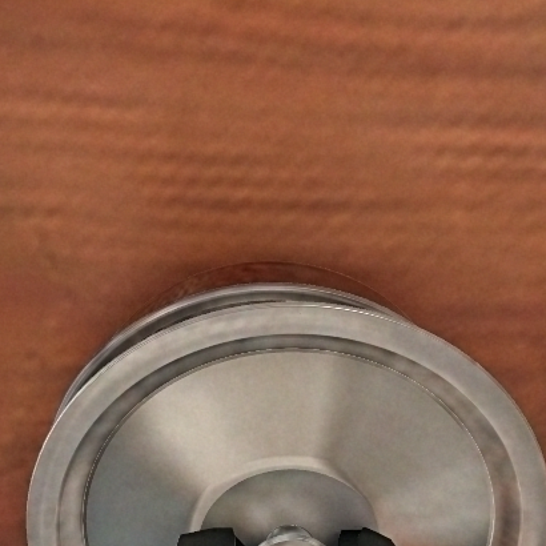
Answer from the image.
**Work out how far point (377, 169) is from the camera's viewpoint.
1: 1236 mm
2: 182 mm
3: 653 mm
4: 345 mm**
2

**What's the camera depth reading for point (460, 381)?
1: 288 mm
2: 145 mm**
2

**For this image, is the camera closer to point (410, 510) or not, when compared with point (244, 249)?
1: Yes
2: No**
1

**Which has the lower depth value, point (200, 261) or point (95, 512)?
1: point (95, 512)
2: point (200, 261)**
1

**what is distance of point (268, 47) to the camera
1: 172 mm
2: 673 mm
3: 271 mm
4: 427 mm**
1

